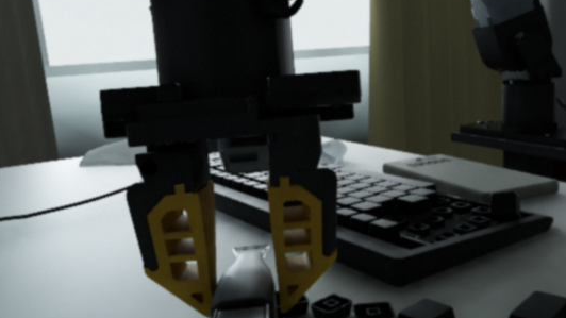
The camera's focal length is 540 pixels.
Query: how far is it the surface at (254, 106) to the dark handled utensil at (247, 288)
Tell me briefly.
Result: The surface at (254, 106) and the dark handled utensil at (247, 288) sit about 71mm from each other.
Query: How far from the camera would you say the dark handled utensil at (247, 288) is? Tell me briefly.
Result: From where the picture was taken, the dark handled utensil at (247, 288) is about 211mm away.
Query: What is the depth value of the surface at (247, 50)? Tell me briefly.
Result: The surface at (247, 50) lies at roughly 205mm from the camera.
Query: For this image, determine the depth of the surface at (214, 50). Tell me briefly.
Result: The surface at (214, 50) appears at a camera distance of 203mm.
